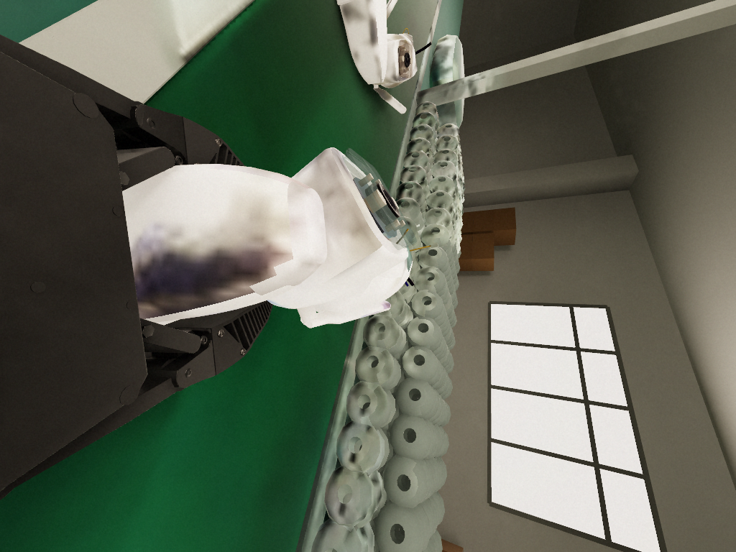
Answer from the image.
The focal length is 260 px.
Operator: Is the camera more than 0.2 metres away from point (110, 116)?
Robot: nope
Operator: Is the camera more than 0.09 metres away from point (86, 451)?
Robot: yep
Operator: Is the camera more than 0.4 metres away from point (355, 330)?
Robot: yep
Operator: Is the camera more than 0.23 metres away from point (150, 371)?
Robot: nope
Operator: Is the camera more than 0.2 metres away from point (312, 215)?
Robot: nope
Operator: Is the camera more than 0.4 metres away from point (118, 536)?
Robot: nope
